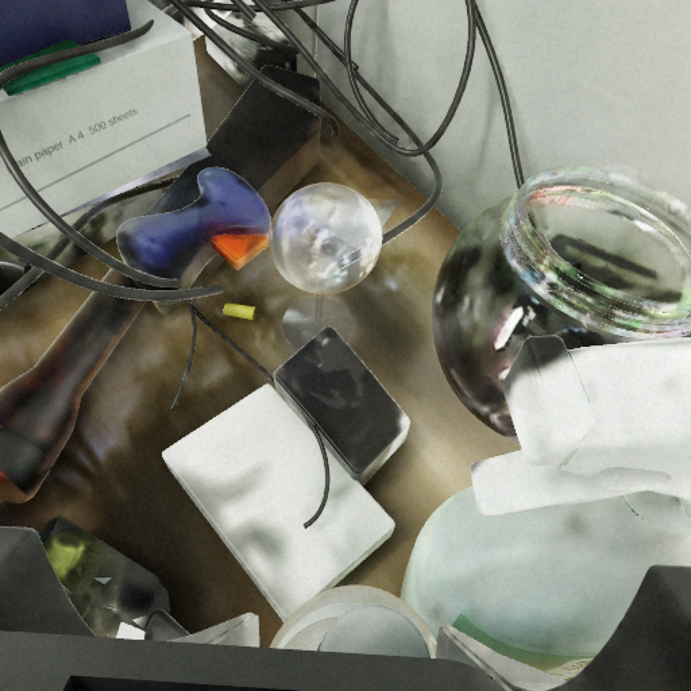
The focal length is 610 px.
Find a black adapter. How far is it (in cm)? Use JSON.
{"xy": [342, 425], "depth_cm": 35.8}
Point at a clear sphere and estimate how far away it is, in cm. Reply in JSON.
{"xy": [336, 258], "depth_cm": 34.5}
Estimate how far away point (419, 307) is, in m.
0.469
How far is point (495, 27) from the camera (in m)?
0.455
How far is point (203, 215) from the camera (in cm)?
41.1
